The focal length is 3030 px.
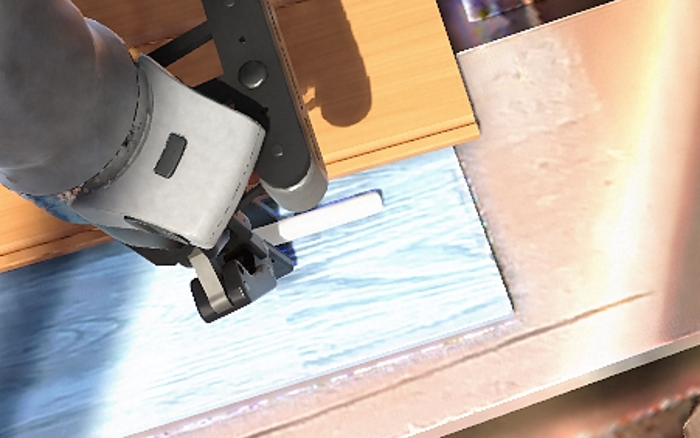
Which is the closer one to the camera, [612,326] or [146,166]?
[146,166]

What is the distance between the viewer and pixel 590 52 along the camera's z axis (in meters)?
1.665

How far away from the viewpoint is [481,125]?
5.422 feet

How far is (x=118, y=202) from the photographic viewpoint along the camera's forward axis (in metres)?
1.400

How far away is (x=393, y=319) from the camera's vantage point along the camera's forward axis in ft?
5.269

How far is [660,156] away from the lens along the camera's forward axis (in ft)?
5.398

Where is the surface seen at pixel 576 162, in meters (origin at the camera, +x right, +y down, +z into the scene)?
(0.123, -0.031, 1.645)

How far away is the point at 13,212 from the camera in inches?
64.04

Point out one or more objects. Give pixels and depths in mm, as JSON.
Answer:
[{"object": "white marker pen", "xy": [275, 236], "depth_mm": 1613}]

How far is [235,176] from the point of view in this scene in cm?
139.7

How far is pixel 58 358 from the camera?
5.260 feet

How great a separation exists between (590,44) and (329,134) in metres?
0.154

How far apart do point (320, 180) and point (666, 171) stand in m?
0.279

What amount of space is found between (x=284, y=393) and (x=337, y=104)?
161mm

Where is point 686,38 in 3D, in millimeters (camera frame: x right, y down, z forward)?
(185, -99, 1667)

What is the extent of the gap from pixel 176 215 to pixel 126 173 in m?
0.031

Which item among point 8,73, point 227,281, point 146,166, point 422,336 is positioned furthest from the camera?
point 422,336

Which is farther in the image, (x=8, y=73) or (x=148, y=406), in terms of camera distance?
(x=148, y=406)
